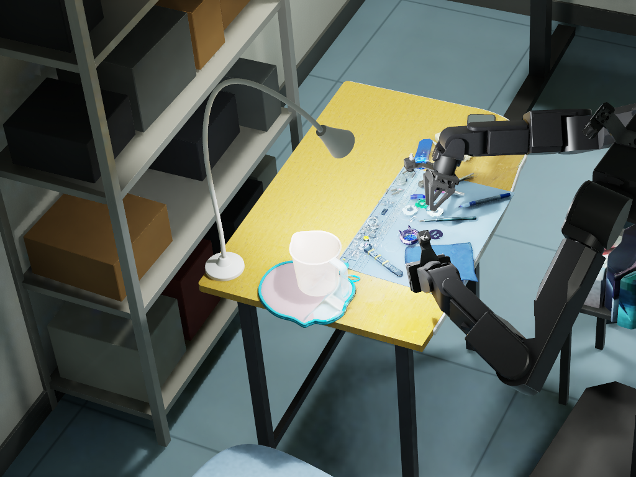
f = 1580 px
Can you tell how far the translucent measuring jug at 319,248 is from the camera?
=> That's 3.92 meters.
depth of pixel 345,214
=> Its depth is about 4.12 meters.
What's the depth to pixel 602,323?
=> Roughly 4.80 meters from the viewpoint.
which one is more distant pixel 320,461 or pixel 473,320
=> Pixel 320,461 is deeper.
